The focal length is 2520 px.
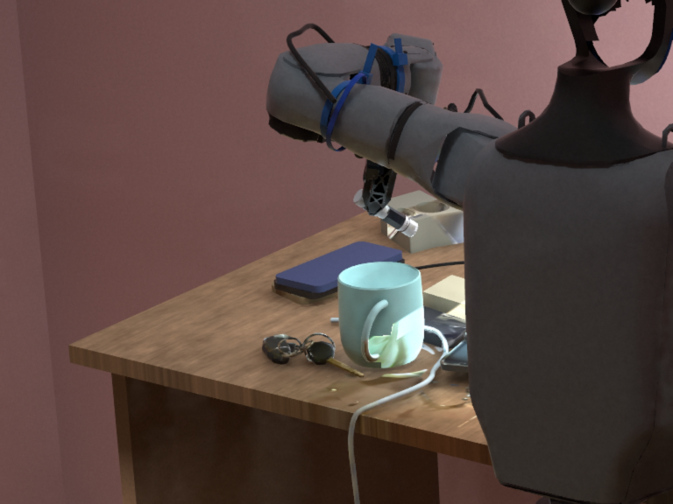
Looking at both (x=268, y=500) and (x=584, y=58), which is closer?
(x=584, y=58)

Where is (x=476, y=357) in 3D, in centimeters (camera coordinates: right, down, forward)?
(11.6, 8.8, 209.7)

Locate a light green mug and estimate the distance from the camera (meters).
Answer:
[367,312], 2.515 meters

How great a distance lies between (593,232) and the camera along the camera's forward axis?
78.26 inches

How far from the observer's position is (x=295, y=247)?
9.619 ft

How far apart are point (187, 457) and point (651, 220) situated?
3.120ft

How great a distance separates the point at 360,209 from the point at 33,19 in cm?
62.8

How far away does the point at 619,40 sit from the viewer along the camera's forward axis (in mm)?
2903

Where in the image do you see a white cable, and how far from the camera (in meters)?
(445, 342), 2.571 meters

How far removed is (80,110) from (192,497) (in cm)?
92.1

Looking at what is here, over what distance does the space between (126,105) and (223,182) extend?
19.7 centimetres

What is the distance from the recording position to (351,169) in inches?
127.71

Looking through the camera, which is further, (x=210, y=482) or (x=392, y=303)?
(x=210, y=482)

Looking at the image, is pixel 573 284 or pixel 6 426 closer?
pixel 573 284

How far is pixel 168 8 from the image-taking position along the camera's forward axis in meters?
3.388

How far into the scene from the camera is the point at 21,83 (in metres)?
3.628

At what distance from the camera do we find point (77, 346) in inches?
104.63

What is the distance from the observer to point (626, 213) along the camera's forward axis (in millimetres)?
1971

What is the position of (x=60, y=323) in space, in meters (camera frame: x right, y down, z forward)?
(-0.409, 0.106, 3.729)
